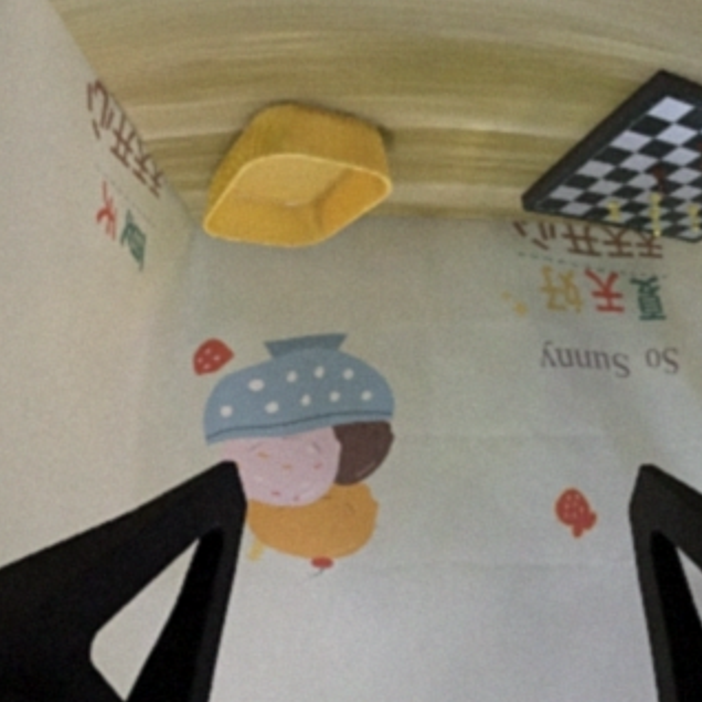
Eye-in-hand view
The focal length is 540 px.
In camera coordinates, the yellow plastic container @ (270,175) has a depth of 67.0 centimeters.
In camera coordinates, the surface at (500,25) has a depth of 39.1 centimeters.
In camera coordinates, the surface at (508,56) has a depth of 43.0 centimeters.
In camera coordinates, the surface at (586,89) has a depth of 46.1 centimeters.
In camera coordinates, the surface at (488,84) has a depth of 47.6 centimeters.
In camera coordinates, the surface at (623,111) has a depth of 46.8 centimeters.
